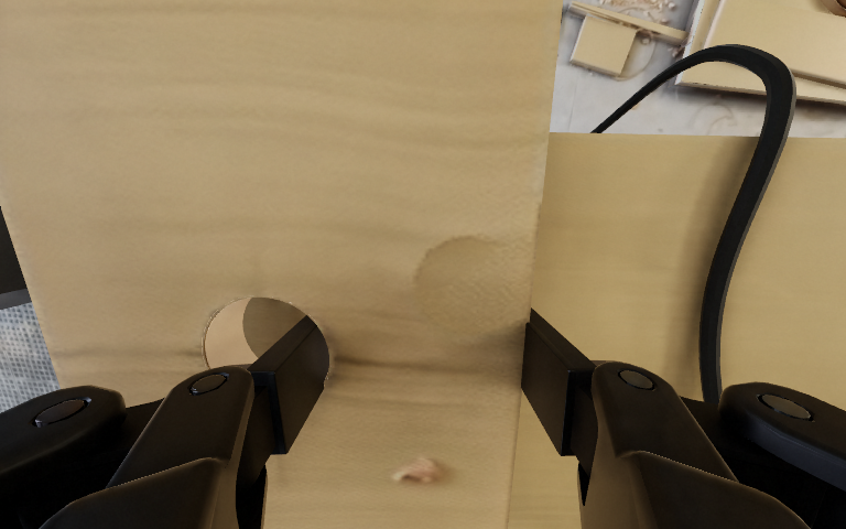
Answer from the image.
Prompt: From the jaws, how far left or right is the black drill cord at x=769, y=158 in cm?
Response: right 14.2

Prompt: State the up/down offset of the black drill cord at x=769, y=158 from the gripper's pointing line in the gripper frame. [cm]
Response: up 6.4

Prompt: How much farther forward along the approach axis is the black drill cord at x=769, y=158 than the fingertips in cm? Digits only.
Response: 2.3

